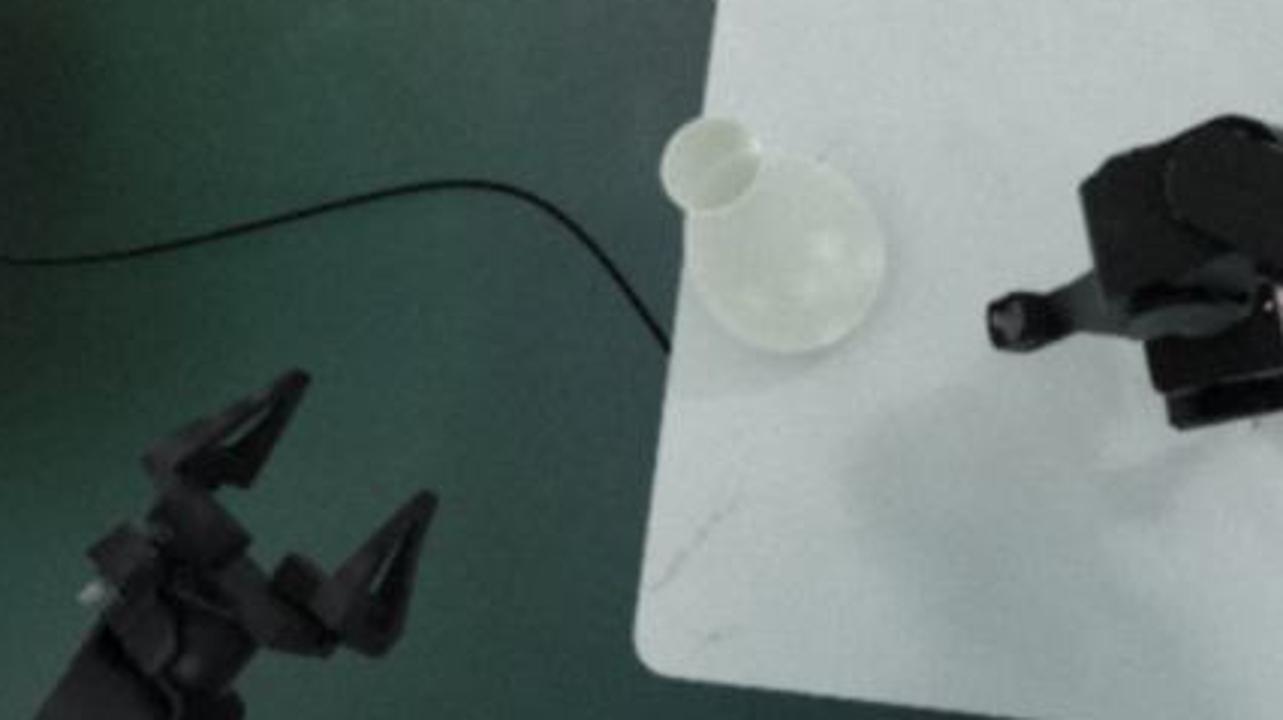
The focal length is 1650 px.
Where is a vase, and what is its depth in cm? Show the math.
Position in the image: (820, 245)
Edge pixels: (719, 321), (805, 157)
Size in the image = sqrt((805 - 719)**2 + (321 - 157)**2) = 185 px
Actual size ~ 10.9 cm
Depth = focal length * actual size / size in the image = 1650 * 10.9 / 185 = 97.2 cm
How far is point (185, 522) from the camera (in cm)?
81.6
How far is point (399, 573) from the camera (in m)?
0.821
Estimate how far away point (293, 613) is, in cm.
84.0
